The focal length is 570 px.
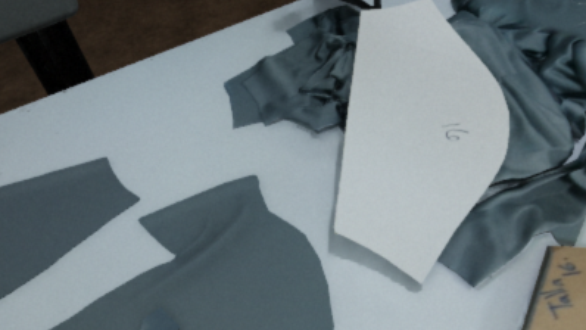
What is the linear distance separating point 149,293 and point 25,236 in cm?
19.9

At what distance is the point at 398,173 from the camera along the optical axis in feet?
2.064

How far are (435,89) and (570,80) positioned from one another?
167mm

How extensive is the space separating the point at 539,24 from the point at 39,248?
2.359 feet

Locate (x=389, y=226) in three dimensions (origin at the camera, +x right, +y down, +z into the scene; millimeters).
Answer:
(101, 64, 593)

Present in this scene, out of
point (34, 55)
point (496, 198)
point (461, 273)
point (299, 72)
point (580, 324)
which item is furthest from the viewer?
point (34, 55)

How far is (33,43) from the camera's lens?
1.123 metres

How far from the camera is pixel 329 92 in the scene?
0.758 m

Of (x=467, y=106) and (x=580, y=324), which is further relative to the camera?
(x=467, y=106)

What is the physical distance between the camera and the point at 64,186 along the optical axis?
2.441ft

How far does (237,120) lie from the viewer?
0.784 metres

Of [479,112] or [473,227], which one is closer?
[473,227]

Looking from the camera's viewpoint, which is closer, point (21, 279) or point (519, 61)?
point (21, 279)

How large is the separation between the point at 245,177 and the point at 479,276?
29.8cm

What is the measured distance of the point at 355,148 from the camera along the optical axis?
25.59 inches

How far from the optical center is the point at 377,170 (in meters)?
0.632

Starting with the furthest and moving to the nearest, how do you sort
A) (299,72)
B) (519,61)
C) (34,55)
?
(34,55) > (299,72) > (519,61)

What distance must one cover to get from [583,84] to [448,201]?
25.0cm

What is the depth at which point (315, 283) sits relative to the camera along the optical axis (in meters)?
0.596

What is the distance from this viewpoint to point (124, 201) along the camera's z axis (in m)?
0.712

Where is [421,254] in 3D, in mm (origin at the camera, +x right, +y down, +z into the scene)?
(131, 90, 574)

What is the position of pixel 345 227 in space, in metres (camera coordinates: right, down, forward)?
(0.055, 0.065, 0.592)

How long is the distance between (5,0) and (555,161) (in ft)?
2.820
